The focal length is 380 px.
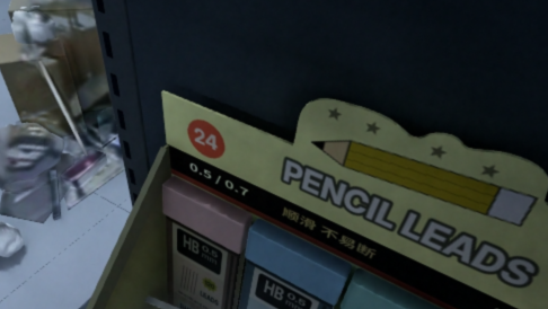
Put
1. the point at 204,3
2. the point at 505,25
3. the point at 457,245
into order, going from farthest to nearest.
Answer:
1. the point at 204,3
2. the point at 457,245
3. the point at 505,25

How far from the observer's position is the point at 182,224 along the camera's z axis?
20.2 centimetres

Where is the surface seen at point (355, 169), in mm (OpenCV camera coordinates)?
(30, 6, 142)

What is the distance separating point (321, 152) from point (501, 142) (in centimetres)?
6.2

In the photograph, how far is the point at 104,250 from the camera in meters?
1.68

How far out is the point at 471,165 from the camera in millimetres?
120

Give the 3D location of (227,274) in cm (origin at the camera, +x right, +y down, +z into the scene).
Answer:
(-2.5, 6.4, 20.4)

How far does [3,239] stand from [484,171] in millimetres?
1879

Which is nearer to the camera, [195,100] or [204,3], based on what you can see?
[204,3]

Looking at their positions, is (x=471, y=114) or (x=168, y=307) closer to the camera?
(x=471, y=114)

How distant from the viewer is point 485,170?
0.12 m

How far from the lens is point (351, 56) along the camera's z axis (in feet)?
0.47

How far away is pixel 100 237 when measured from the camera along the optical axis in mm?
1732

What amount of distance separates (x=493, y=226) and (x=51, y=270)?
1.82m

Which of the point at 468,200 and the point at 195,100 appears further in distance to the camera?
the point at 195,100

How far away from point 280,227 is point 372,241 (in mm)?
45

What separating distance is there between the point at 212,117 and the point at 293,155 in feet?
0.13

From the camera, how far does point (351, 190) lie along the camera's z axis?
0.485 feet

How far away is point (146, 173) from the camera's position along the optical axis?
265 mm

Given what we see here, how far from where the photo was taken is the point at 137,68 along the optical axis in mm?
213

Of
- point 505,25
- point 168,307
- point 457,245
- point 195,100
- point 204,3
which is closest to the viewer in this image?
point 505,25

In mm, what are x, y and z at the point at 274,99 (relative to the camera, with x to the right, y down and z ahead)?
(0, -25, 175)

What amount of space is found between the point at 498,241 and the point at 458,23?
74mm
